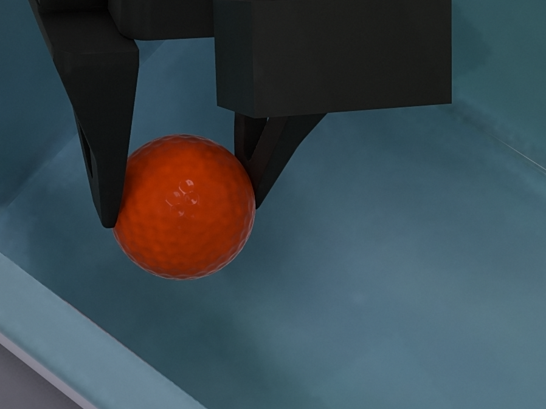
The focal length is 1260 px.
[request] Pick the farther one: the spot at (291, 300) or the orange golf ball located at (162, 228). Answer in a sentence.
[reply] Between the spot at (291, 300) and the orange golf ball located at (162, 228), the greater distance from the camera belongs to the spot at (291, 300).
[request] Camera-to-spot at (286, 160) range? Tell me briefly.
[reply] The spot at (286, 160) is at a depth of 36.2 cm.
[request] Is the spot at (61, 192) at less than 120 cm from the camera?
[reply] yes
